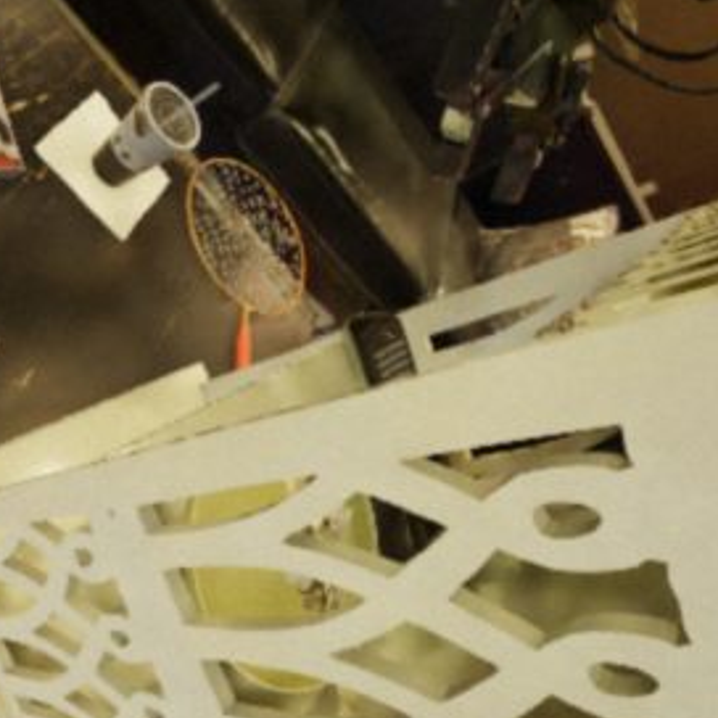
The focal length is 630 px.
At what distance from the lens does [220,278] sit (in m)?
1.053

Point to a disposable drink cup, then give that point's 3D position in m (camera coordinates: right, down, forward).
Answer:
(117,170), at (-0.345, -0.266, 0.871)

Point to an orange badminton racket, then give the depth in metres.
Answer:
[246, 360], 1.013 metres

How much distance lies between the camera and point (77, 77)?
0.911m

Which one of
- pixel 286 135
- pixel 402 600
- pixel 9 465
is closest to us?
pixel 402 600

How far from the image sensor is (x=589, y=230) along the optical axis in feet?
6.255

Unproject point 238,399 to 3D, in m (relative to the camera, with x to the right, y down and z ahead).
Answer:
(-0.089, 0.030, 0.451)

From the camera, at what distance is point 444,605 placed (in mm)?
250

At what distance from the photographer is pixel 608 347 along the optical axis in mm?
196

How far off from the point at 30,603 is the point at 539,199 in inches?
70.23

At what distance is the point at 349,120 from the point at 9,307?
1025mm

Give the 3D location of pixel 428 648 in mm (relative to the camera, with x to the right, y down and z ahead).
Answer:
(49, 216, 474)

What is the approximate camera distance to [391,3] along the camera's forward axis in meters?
1.675

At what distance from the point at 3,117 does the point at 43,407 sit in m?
0.372

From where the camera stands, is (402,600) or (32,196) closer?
(402,600)

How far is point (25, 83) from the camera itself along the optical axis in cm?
83.3

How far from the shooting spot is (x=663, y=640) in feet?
0.697

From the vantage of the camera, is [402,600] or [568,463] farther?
[402,600]

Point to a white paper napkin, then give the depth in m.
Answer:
(72, 164), 0.860 m

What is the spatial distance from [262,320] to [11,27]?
0.567 meters
